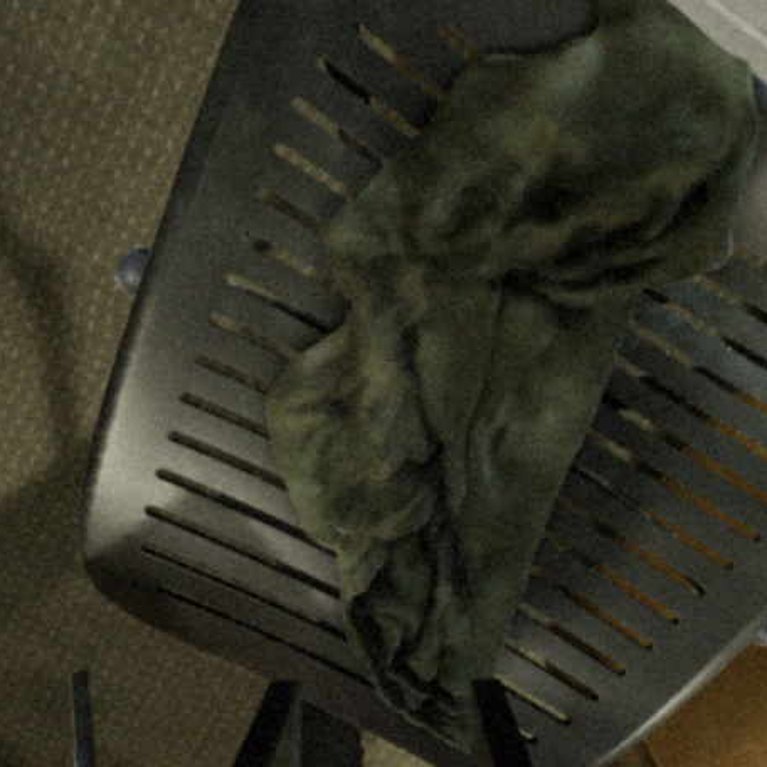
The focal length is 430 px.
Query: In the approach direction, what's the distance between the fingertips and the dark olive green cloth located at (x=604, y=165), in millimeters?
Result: 104 mm
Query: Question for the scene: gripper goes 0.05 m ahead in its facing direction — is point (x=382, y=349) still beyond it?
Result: yes
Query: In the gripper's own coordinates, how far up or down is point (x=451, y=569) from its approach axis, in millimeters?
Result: 29 mm down
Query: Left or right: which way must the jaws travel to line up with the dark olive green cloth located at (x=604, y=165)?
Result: right
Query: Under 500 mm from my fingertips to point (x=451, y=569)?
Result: yes
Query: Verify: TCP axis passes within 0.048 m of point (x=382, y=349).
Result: no
